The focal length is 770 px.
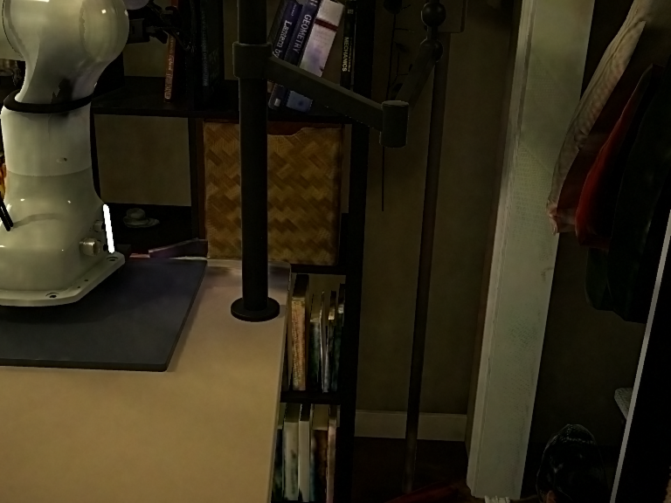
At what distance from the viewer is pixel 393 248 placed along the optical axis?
2.19 m

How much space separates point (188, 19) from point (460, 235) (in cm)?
97.8

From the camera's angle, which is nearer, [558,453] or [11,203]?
[11,203]

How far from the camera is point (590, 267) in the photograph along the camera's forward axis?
69.85 inches

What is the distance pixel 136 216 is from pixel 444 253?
850mm

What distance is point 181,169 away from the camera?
2124 mm

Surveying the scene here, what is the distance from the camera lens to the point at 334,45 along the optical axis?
1985 millimetres

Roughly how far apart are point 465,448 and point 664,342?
145.8cm

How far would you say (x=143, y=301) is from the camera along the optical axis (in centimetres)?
105.7

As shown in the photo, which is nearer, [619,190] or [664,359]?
[664,359]

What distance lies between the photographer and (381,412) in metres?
2.38

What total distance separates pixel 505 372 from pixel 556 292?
344 mm

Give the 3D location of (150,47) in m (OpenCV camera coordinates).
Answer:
(-0.478, -0.528, 2.003)

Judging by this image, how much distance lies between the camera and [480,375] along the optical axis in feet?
6.83

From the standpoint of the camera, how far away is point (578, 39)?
169.9 centimetres

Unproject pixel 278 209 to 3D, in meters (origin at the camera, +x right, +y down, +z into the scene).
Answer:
(-0.128, -0.095, 1.732)

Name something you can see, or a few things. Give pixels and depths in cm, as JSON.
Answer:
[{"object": "dark blue book", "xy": [312, 10], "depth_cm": 158.9}]

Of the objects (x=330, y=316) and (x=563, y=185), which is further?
(x=330, y=316)
